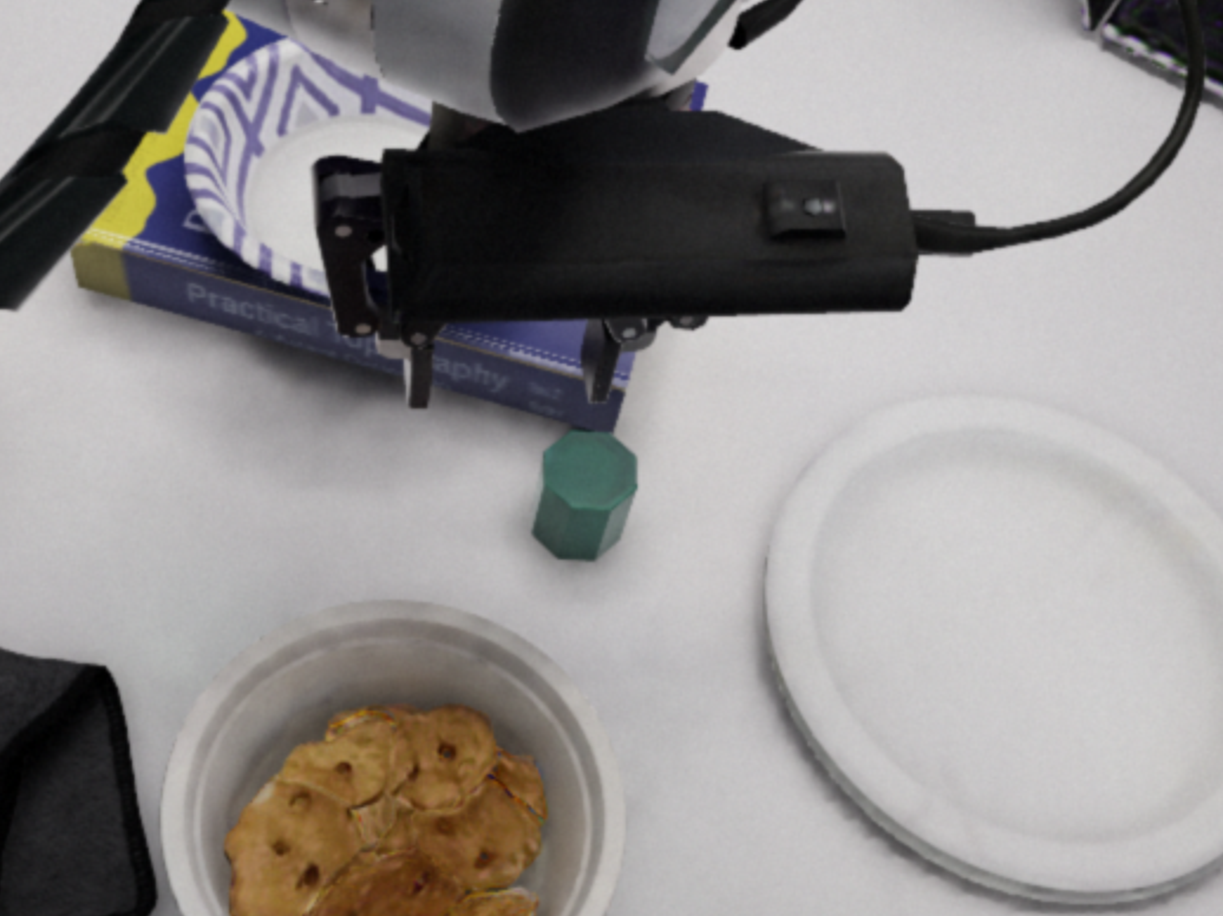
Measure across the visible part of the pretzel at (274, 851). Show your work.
True size ≈ 3.6 cm
Edge pixels: (238, 822), (320, 888)
Apparent size = sqrt((320 - 238)^2 + (888 - 822)^2) = 105 px
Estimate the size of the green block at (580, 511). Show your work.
True size ≈ 5.3 cm
Edge pixels: (569, 559), (599, 432)
Apparent size = sqrt((599 - 569)^2 + (559 - 432)^2) = 130 px
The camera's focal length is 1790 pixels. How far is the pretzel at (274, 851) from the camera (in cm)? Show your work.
Depth = focal length * true size / apparent size = 1790 * 3.6 / 105 = 61.4 cm
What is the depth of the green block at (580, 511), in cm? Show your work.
Depth = focal length * true size / apparent size = 1790 * 5.3 / 130 = 73.0 cm
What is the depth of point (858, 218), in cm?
45.2
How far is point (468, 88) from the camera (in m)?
0.345
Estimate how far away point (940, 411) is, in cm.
78.3
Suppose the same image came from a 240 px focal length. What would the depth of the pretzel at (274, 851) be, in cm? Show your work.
Depth = focal length * true size / apparent size = 240 * 3.6 / 105 = 8.2 cm
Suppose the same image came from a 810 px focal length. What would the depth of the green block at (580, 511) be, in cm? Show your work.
Depth = focal length * true size / apparent size = 810 * 5.3 / 130 = 33.0 cm
